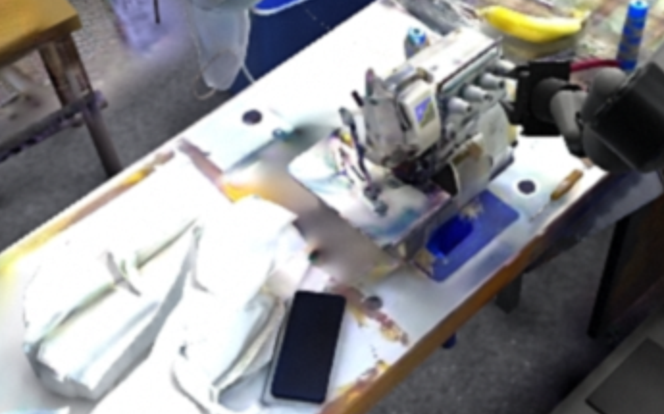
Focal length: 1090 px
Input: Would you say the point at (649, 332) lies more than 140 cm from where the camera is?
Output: Yes.
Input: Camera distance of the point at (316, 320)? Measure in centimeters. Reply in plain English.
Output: 152 cm or so.
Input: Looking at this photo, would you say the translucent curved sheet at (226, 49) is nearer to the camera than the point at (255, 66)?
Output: Yes.
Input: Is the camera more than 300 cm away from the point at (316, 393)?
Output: No.
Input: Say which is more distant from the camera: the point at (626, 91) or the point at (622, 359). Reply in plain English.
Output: The point at (622, 359) is farther.
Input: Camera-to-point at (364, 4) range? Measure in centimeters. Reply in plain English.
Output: Close to 274 cm.
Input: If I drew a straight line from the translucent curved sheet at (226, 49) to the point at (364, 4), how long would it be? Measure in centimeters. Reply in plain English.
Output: 117 cm or so.
